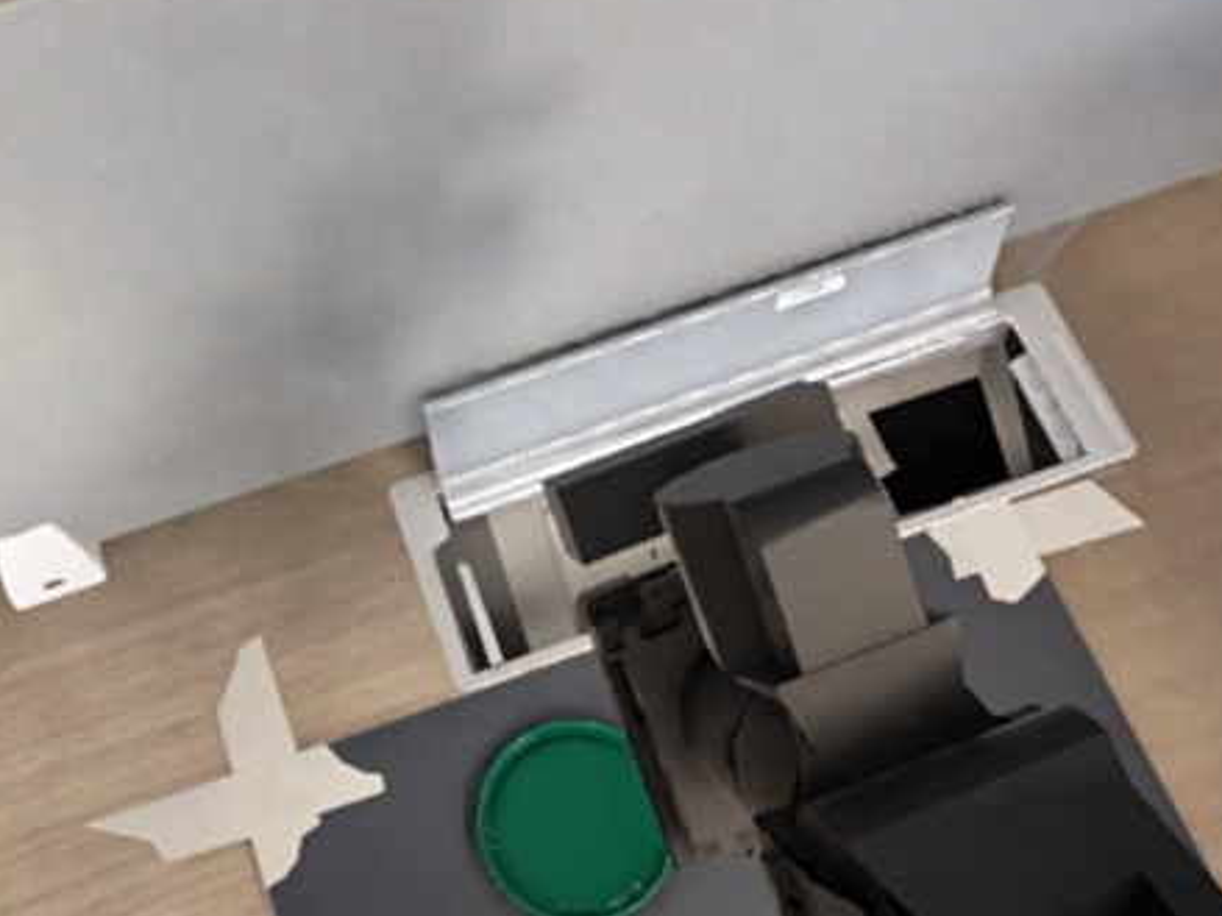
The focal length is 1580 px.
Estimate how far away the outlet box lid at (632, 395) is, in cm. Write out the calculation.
Physical size: about 30.6 cm
Edge pixels: (434, 465), (993, 269)
Size in pixels = sqrt((993 - 434)^2 + (465 - 269)^2) = 592 px
Depth = focal length * physical size / size in pixels = 1580 * 30.6 / 592 = 81.7 cm
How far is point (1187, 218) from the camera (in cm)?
84.6
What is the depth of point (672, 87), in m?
0.599
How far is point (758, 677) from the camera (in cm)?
40.1
